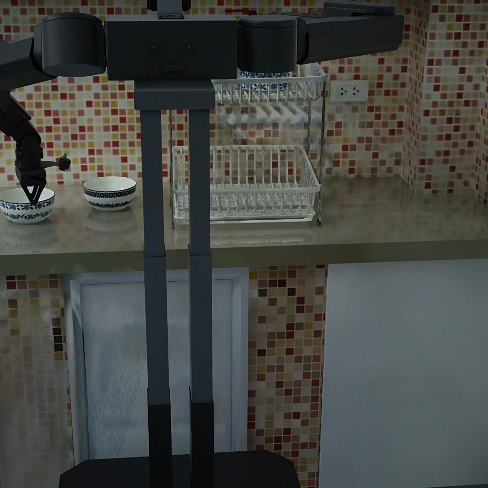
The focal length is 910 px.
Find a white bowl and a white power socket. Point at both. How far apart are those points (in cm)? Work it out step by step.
White bowl: at (106, 199), depth ≈ 254.0 cm
White power socket: at (358, 89), depth ≈ 281.4 cm
Difference across the image ≈ 82.1 cm
Depth difference = 281.4 - 254.0 = 27.4 cm
Total distance = √(difference across the image² + depth difference²) = √(82.1² + 27.4²) = 86.6 cm
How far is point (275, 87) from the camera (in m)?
2.424
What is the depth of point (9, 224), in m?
2.469
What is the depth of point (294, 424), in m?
2.542
